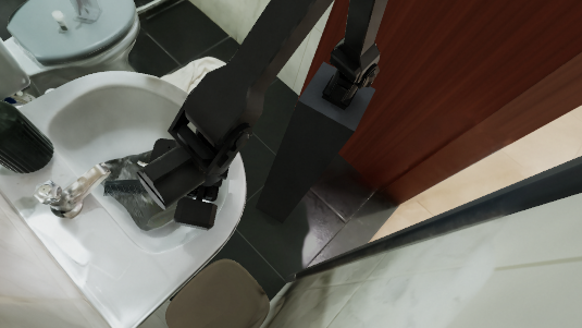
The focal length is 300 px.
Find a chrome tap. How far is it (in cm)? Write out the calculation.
Position in the image: (64, 204)
Endpoints: (56, 215), (104, 163)
Size in pixels = √((104 − 56)² + (215 − 163)²) = 71 px
True size ≈ 11.0 cm
Distance = focal length × true size ÷ size in pixels = 300 × 11.0 ÷ 71 = 46.5 cm
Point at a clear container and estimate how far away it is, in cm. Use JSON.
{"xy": [88, 3], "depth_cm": 104.1}
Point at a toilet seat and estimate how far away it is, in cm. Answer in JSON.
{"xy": [125, 34], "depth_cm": 114.3}
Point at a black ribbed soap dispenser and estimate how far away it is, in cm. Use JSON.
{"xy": [16, 143], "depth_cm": 43.3}
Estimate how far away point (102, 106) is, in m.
0.61
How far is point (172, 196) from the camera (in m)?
0.35
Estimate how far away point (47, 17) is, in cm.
108.3
